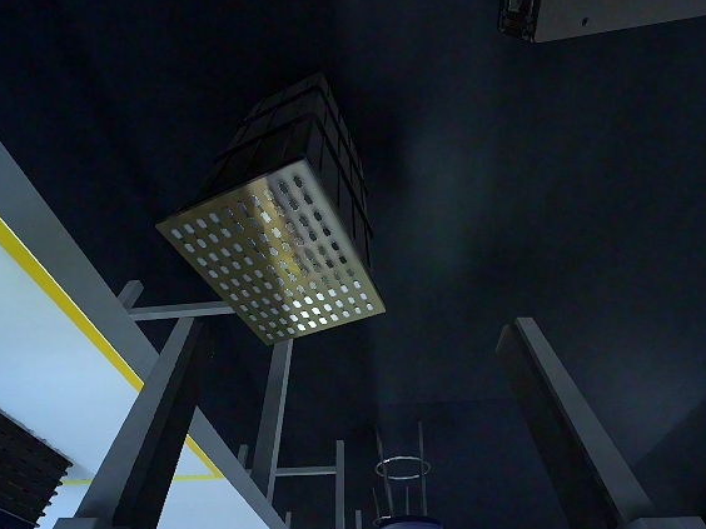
Question: In this picture, how far from the camera is the tall dark box at pixel column 309, row 133? Use mm.
Answer: Its depth is about 484mm.

Question: How far does the camera sit from the dark trays at pixel column 24, row 462? Use mm.
Answer: 317mm, roughly.

Question: Estimate the true distance between the spot at column 228, row 274 and the perforated rectangular slab at pixel column 252, row 255. Use mm.
Answer: The distance is about 54mm.

Question: Which is farther out, the spot at column 228, row 274 or the spot at column 510, row 290?
Answer: Farther: the spot at column 510, row 290

